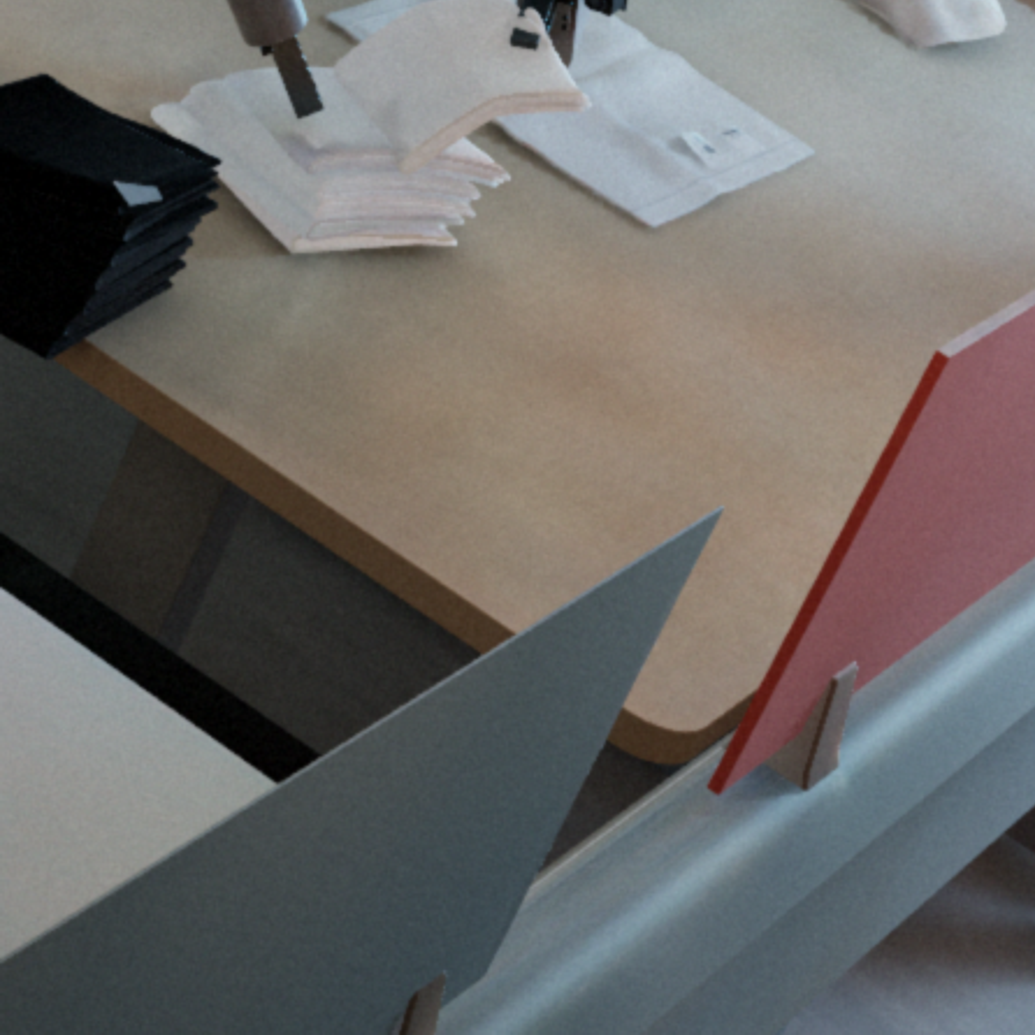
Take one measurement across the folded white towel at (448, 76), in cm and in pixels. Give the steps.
Physical size ≈ 14.1 cm
Edges: (360, 108), (549, 40)
Apparent size = √((549 − 360)² + (108 − 40)²) = 201 px
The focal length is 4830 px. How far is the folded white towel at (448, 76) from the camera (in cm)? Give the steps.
Depth = focal length × physical size ÷ apparent size = 4830 × 14.1 ÷ 201 = 338.8 cm
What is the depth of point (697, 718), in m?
2.987
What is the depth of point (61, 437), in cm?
447.4
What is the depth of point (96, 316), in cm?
305.6
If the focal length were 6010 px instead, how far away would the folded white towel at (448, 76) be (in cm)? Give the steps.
Depth = focal length × physical size ÷ apparent size = 6010 × 14.1 ÷ 201 = 421.6 cm
